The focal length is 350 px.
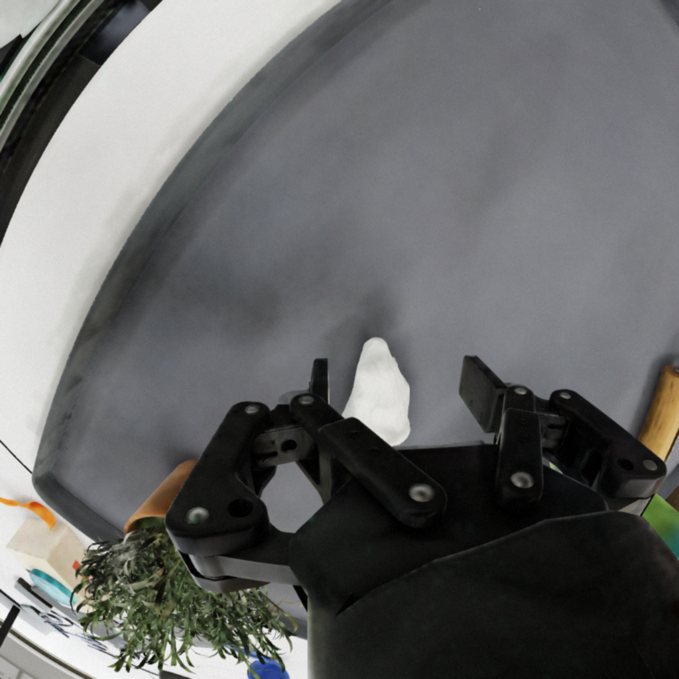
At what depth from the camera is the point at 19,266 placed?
0.181 meters

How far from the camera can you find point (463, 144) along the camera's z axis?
6.71 inches

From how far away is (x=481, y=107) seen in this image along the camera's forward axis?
162 mm

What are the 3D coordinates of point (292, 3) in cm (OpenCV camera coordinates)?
(-2.9, -20.3, 13.8)

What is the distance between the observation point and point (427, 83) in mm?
157

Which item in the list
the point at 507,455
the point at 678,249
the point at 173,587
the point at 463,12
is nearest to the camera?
the point at 507,455

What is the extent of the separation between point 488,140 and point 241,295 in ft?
0.574

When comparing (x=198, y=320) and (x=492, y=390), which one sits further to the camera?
(x=198, y=320)

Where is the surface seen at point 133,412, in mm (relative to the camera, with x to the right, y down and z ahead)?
(-152, 54, 221)

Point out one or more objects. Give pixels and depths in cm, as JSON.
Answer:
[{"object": "potted plant", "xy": [153, 583], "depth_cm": 12.1}]

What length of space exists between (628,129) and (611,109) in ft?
0.073

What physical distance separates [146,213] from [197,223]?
0.105 ft

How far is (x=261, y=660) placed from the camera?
0.487ft

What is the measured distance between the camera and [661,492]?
289 millimetres

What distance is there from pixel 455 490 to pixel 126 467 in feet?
0.894

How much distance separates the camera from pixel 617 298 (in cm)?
20.6

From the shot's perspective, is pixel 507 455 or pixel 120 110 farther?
pixel 120 110

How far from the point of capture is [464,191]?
18.0 centimetres
